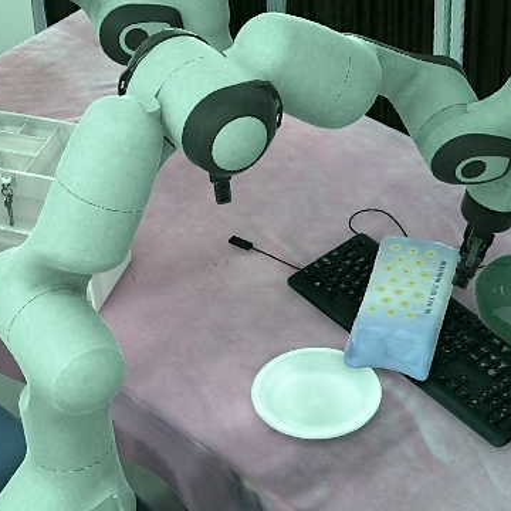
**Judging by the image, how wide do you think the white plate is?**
Roughly 18 centimeters.

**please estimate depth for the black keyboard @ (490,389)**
Roughly 228 centimeters.

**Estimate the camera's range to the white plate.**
Roughly 234 centimeters.

